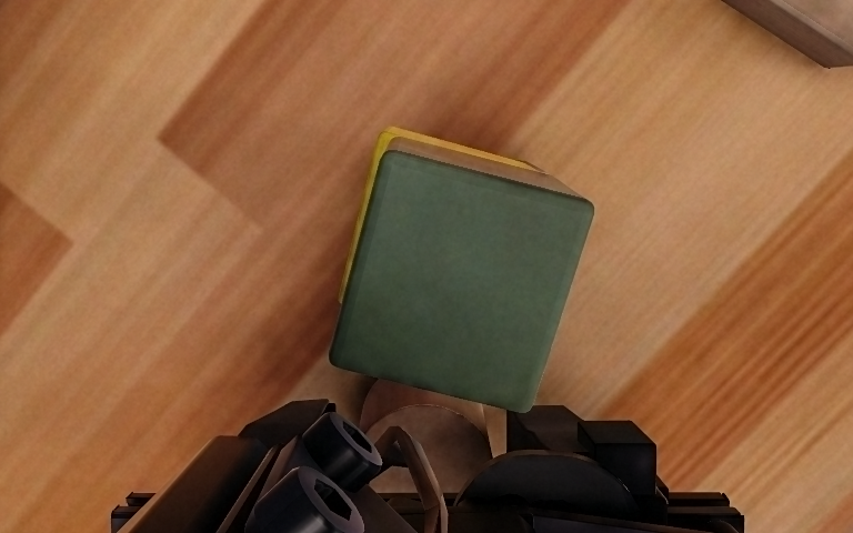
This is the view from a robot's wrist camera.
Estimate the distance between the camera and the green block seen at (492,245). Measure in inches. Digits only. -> 3.9
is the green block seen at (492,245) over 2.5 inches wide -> No
